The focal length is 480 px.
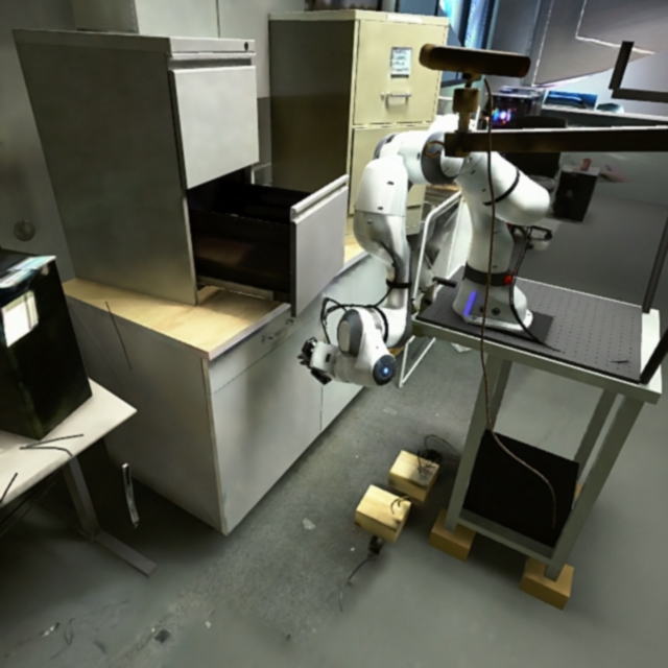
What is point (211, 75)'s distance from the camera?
121.6 centimetres

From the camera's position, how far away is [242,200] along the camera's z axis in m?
1.591

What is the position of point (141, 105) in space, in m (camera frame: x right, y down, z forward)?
(-0.466, -0.552, 1.162)

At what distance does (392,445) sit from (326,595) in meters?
0.766

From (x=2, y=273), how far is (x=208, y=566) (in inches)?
45.86

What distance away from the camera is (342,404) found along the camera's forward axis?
2221 millimetres

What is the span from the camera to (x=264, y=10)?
1972 mm

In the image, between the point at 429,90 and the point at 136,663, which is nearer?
the point at 136,663

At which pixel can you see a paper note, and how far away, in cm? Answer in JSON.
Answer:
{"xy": [398, 56], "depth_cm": 162.0}

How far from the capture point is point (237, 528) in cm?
179.8

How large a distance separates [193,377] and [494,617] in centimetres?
123.6

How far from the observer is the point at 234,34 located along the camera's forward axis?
186.4 centimetres

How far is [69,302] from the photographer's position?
1459 millimetres

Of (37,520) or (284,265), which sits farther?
(37,520)

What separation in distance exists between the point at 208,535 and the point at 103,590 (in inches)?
14.29

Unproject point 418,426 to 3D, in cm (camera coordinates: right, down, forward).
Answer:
(40.6, 44.7, 232.1)

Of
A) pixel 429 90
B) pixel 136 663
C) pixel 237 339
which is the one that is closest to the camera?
pixel 237 339

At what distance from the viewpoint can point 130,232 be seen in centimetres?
136.7

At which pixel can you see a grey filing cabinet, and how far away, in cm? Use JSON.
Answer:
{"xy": [172, 181], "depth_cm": 123.3}
